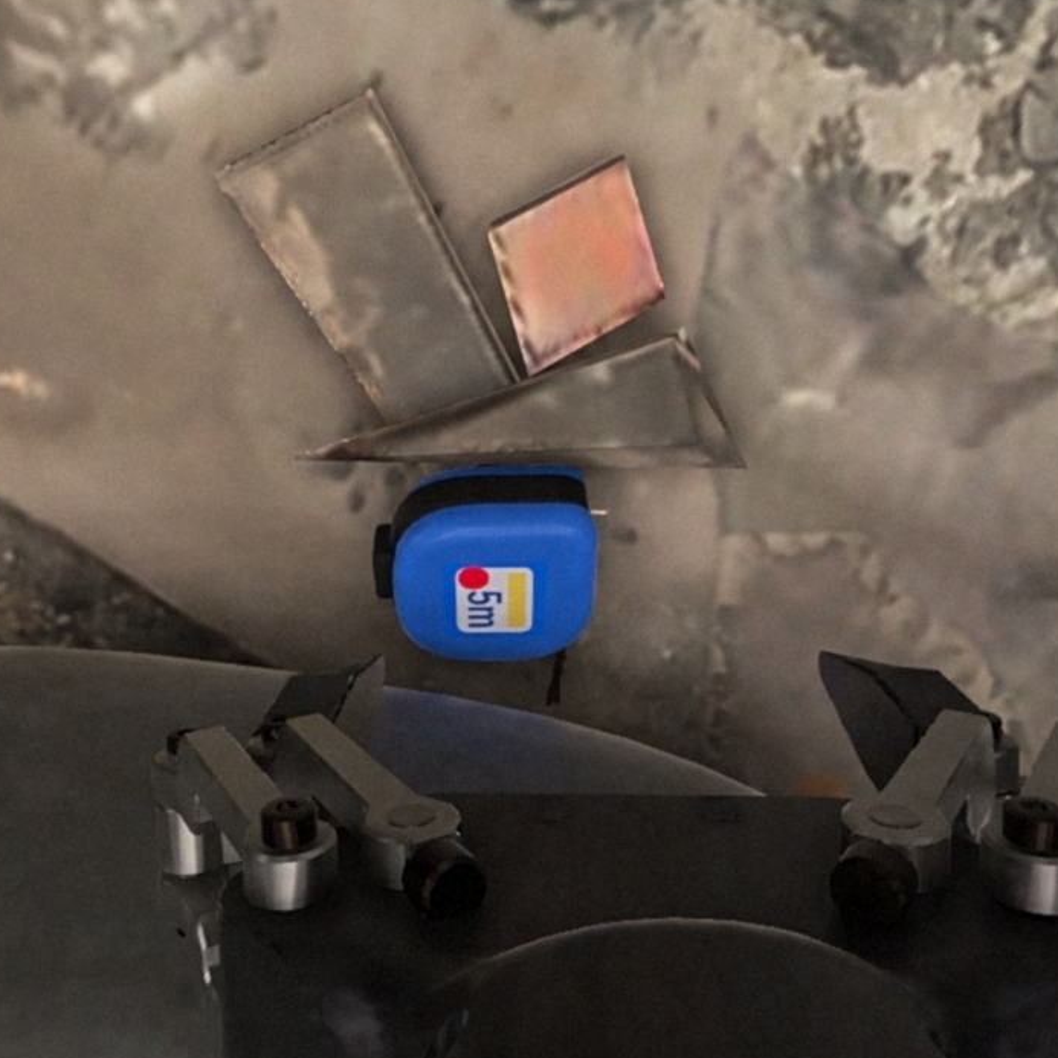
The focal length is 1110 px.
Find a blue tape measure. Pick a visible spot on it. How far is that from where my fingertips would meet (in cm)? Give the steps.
Where the fingertips would meet: pixel (597, 657), depth ≈ 23.2 cm
Blue tape measure: pixel (503, 582), depth ≈ 32.3 cm
Forward = object depth − fingertip depth = 32.3 − 23.2 = 9.1 cm
Right of the fingertips ≈ -1.7 cm
Down from the fingertips ≈ -0.1 cm
Straight-line distance = √(forward² + right² + down²) = √(9.1² + (-1.7)² + (-0.1)²) = 9.3 cm
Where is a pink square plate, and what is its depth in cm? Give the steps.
Pixel: (594, 255)
Edges: (554, 187), (597, 337)
Apparent size = √((597 − 554)² + (337 − 187)²) = 156 px
True size ≈ 4.5 cm
Depth = focal length × true size ÷ apparent size = 1110 × 4.5 ÷ 156 = 32.0 cm
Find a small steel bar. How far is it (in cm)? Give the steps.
Pixel: (387, 284)
Edges: (304, 306), (445, 234)
Apparent size = √((445 − 304)² + (306 − 234)²) = 158 px
True size ≈ 4.6 cm
Depth = focal length × true size ÷ apparent size = 1110 × 4.6 ÷ 158 = 32.3 cm
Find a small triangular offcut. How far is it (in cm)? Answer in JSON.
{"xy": [675, 419], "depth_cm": 32.6}
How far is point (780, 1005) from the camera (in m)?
0.079
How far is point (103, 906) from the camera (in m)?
0.216
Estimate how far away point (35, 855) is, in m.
0.226
